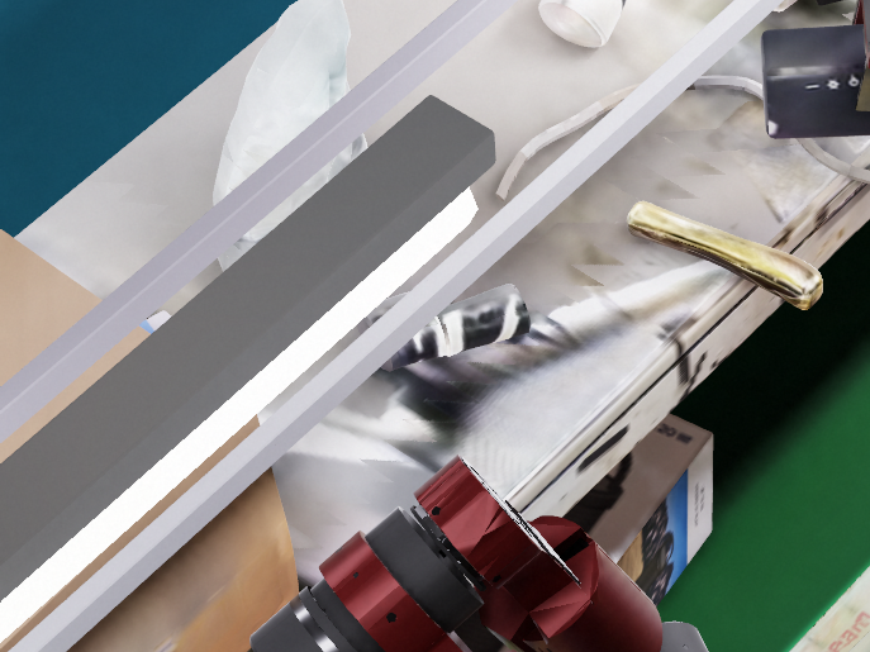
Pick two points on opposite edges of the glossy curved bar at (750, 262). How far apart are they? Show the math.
True size: about 13.7 cm
Edges: (630, 209), (821, 293)
Apparent size = sqrt((821 - 630)^2 + (293 - 209)^2) = 209 px
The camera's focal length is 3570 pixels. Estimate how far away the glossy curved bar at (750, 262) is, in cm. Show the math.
Depth = focal length * true size / apparent size = 3570 * 13.7 / 209 = 234.0 cm
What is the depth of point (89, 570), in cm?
194.5
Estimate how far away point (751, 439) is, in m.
2.812
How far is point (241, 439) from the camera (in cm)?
201.3
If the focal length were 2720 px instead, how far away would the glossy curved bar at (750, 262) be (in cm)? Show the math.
Depth = focal length * true size / apparent size = 2720 * 13.7 / 209 = 178.3 cm
